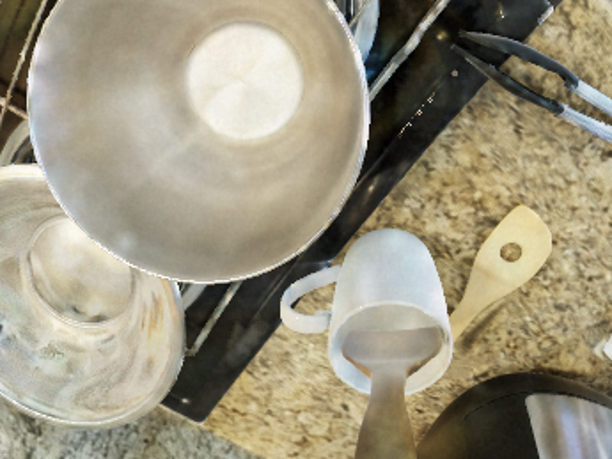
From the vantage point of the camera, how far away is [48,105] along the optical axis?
11.77 inches

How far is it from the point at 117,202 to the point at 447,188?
0.857 feet

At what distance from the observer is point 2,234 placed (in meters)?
0.44

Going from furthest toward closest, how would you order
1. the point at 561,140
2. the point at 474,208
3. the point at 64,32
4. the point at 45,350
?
the point at 45,350 → the point at 474,208 → the point at 561,140 → the point at 64,32

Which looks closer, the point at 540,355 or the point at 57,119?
the point at 57,119

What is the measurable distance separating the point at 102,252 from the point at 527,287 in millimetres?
391

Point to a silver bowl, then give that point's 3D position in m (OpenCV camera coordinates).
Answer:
(174,195), at (-0.093, -0.025, 0.375)

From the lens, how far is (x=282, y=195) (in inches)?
14.41

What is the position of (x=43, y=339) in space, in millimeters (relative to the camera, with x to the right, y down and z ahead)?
(-260, 97, 480)

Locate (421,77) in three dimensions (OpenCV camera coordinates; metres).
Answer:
(0.083, -0.116, 0.387)

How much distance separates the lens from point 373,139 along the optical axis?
41.4cm

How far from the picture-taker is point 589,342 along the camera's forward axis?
0.49 m

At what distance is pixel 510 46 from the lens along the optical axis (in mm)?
333

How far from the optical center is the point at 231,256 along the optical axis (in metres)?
0.33

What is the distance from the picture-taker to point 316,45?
1.153ft

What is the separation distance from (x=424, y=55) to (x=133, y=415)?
14.78 inches

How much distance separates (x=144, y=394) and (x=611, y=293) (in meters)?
0.45

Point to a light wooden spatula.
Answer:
(483, 282)
